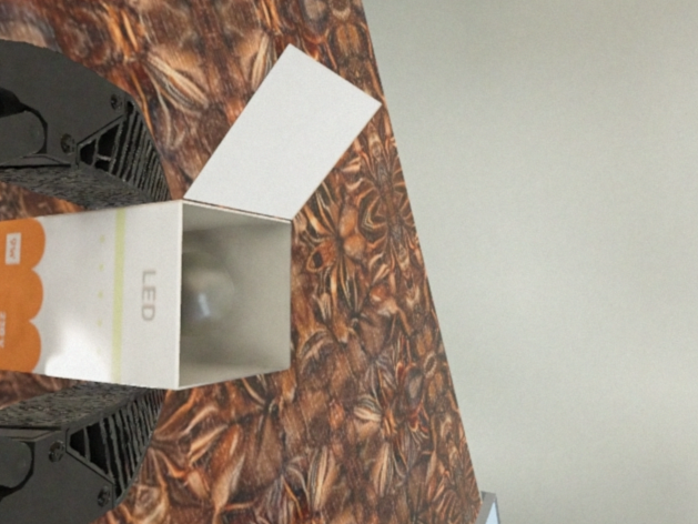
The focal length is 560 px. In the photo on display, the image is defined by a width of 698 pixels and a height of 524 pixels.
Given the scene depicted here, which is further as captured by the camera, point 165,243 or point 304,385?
point 304,385

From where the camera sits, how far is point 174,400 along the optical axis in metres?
0.294

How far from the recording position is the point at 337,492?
1.346 ft

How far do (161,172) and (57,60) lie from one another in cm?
5.7

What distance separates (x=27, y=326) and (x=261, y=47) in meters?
0.243

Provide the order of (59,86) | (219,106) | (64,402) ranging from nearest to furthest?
1. (59,86)
2. (64,402)
3. (219,106)

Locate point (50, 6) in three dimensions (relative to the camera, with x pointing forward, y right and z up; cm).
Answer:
(24.6, -13.1, 11.2)

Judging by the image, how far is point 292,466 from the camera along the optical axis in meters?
0.369

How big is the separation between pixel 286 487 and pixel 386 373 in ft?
0.461

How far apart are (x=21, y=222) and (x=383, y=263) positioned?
32.2cm

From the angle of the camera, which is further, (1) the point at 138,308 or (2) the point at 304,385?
(2) the point at 304,385

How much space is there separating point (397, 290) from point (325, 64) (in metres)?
0.198

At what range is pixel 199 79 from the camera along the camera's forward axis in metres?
0.314

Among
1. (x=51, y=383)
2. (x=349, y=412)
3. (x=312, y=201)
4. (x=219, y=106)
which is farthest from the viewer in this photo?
(x=349, y=412)

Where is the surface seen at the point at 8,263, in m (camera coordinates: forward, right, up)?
(0.185, -0.111, -0.001)

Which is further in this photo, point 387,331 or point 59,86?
point 387,331

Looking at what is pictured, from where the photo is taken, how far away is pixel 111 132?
146 mm

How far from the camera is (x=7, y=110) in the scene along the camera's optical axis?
11.2 centimetres

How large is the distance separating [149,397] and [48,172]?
0.237 feet

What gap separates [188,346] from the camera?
0.209 m

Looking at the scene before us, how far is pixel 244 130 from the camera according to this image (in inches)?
5.62

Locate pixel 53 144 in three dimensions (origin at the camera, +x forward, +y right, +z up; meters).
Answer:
(0.121, -0.063, 0.025)

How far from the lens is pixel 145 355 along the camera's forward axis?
0.149 metres
